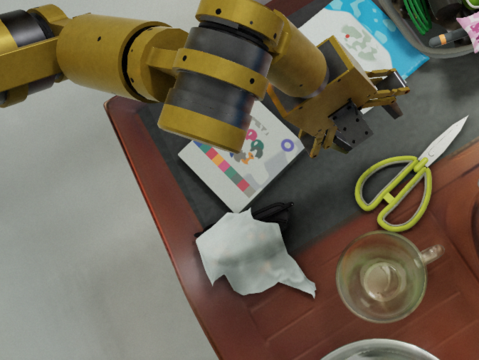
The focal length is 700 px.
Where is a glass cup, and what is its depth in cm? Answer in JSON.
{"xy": [398, 284], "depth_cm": 89.3}
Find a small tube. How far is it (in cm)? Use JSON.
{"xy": [446, 38], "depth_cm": 92.8}
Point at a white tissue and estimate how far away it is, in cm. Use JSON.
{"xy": [263, 264], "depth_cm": 92.2}
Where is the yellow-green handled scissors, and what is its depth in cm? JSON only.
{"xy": [433, 150], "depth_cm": 93.5}
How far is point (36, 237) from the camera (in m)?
1.54
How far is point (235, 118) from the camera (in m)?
0.48
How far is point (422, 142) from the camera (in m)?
0.95
